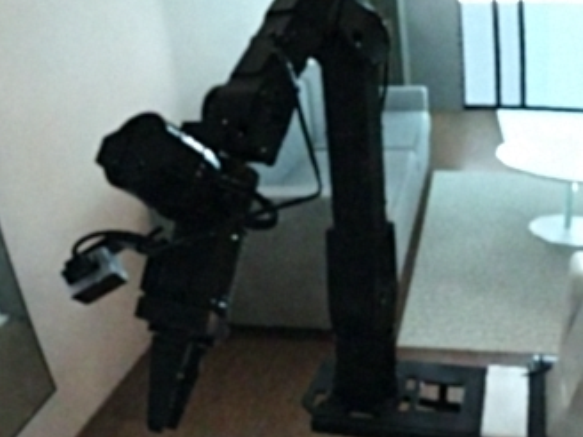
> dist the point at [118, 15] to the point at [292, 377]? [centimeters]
142 centimeters
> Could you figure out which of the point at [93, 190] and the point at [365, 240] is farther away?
The point at [93, 190]
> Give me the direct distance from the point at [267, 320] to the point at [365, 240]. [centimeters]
156 centimeters
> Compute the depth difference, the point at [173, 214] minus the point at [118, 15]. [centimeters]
-156 centimeters
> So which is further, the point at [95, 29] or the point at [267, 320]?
The point at [267, 320]
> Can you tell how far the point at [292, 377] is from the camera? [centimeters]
197 centimeters
